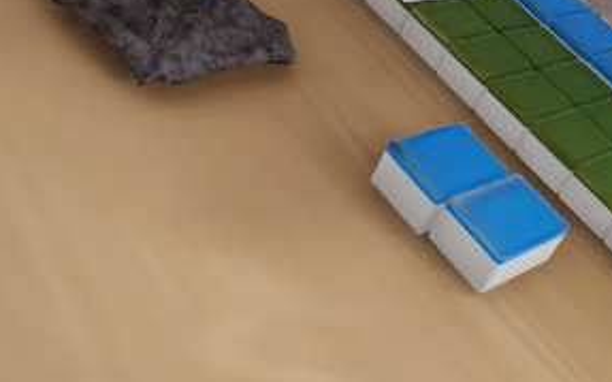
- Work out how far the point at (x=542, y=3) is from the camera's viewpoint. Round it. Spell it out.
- forty-six centimetres
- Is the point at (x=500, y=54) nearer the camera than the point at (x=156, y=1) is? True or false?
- false
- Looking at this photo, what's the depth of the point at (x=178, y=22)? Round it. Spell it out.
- thirty-six centimetres
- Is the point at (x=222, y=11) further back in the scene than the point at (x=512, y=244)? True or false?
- true
